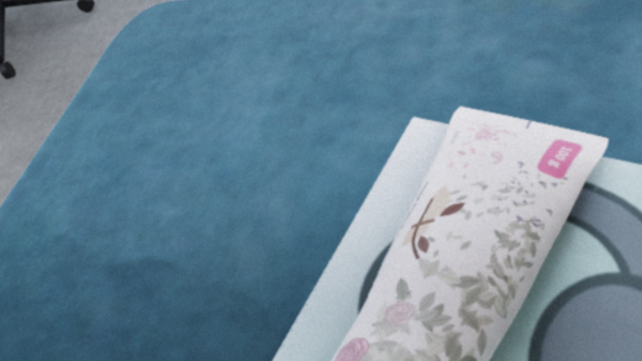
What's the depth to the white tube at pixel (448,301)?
160 mm

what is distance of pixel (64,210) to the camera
399 mm

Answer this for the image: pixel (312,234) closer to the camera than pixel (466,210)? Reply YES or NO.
NO

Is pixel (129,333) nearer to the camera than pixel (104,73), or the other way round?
pixel (129,333)

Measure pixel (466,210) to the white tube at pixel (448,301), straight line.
32 mm

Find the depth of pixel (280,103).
403 mm

